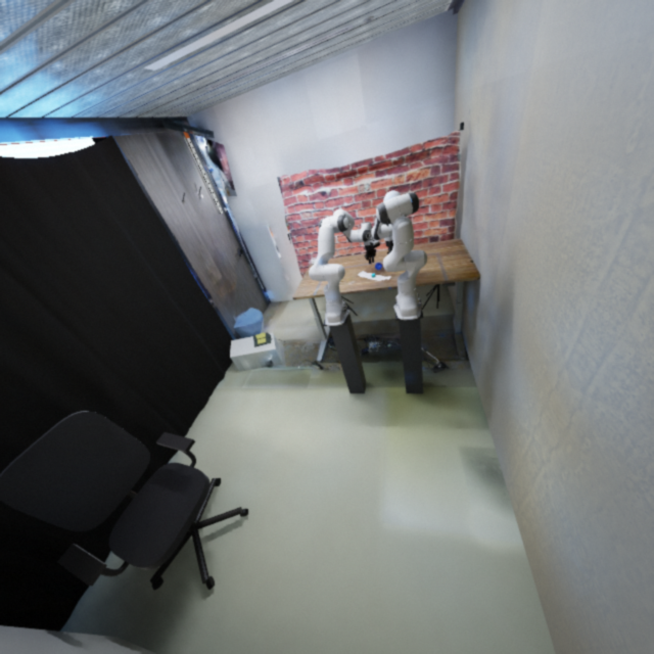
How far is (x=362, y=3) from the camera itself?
1.45 meters

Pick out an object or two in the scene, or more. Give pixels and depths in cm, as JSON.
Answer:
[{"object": "white box", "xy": [252, 346], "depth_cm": 292.6}]

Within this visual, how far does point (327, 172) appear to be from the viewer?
7.471ft

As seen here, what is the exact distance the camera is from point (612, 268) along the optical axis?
2.170ft

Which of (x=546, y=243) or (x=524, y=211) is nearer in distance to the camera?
(x=546, y=243)

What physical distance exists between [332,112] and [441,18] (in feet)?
3.45

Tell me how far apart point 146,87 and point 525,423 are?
2.97 metres

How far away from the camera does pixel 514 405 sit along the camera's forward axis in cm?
135.5

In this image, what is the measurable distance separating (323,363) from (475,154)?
2.17 metres

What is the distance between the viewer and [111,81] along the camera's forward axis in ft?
4.69

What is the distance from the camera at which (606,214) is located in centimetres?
67.1

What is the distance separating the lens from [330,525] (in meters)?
1.61

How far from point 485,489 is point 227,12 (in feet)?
9.20

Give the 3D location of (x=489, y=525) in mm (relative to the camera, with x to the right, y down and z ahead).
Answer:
(911, 1111, 1431)

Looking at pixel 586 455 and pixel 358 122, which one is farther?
pixel 358 122

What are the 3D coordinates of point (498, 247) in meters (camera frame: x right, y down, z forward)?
(0.977, -0.452, 1.461)

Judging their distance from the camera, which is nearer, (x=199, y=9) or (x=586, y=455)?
(x=586, y=455)

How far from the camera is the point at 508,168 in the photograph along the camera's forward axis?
1.26 meters
